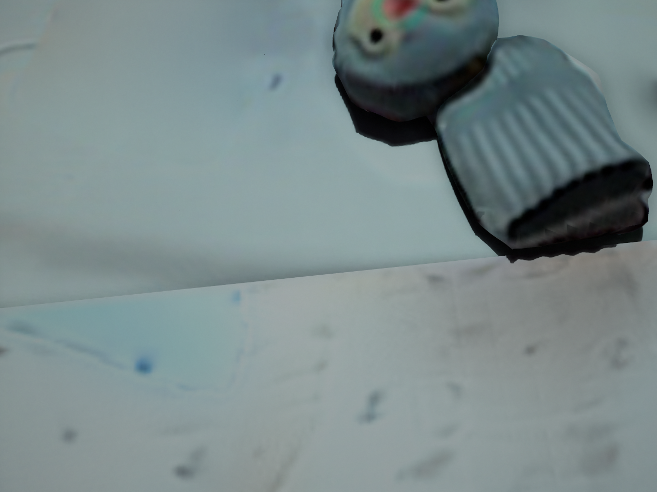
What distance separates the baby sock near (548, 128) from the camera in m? 0.190
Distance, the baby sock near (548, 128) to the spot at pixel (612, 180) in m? 0.022
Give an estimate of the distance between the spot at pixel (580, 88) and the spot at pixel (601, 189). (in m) 0.034
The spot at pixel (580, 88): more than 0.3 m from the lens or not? No
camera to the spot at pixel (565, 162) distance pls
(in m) 0.183
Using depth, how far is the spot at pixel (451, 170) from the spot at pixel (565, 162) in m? 0.031
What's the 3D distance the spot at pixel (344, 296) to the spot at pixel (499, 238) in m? 0.044
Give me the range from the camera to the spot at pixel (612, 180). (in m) 0.179
